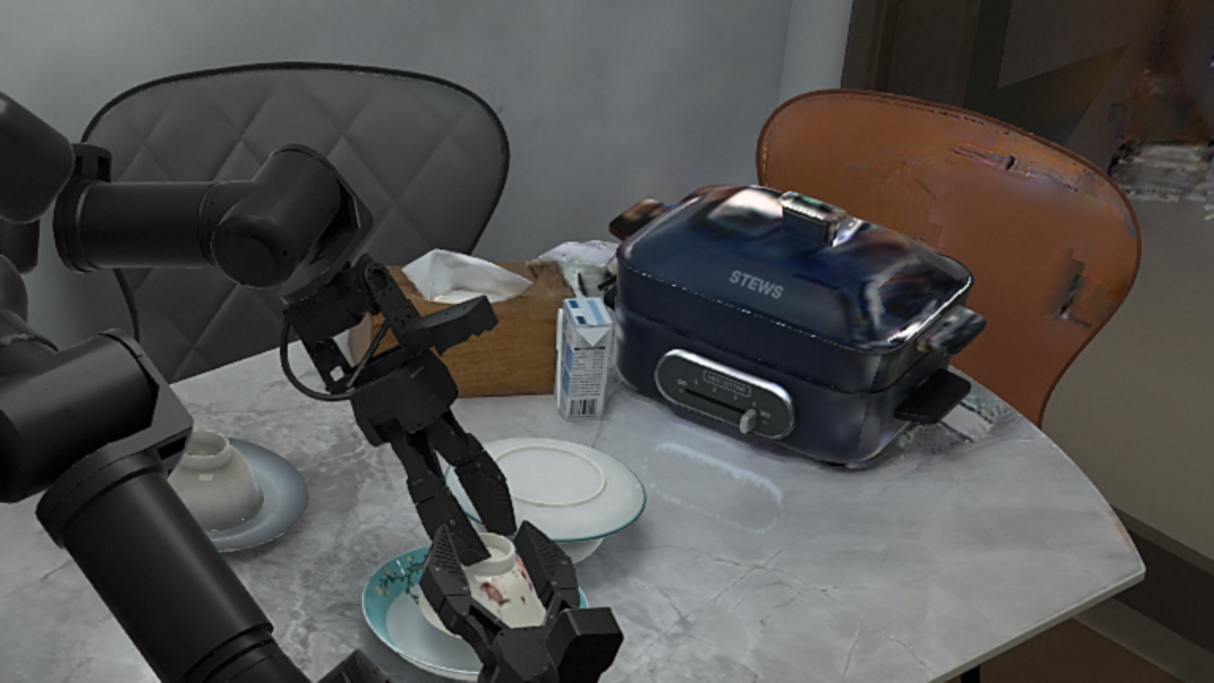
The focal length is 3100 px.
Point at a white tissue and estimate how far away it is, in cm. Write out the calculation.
Location: (465, 272)
Edges: (406, 276), (513, 272)
Apparent size = √((513 - 406)² + (276 - 272)²) = 107 px
Physical size ≈ 10.9 cm
Distance from the camera = focal length × physical size / apparent size = 3100 × 10.9 / 107 = 315.8 cm
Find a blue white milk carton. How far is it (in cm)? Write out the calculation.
Location: (580, 383)
Edges: (580, 420), (586, 298)
Apparent size = √((586 - 580)² + (420 - 298)²) = 122 px
Physical size ≈ 12.3 cm
Distance from the camera = focal length × physical size / apparent size = 3100 × 12.3 / 122 = 312.5 cm
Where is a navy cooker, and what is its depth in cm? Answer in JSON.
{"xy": [659, 294], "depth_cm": 309.5}
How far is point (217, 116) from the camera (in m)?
3.426
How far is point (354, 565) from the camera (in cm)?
286.7
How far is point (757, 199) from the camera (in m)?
3.189
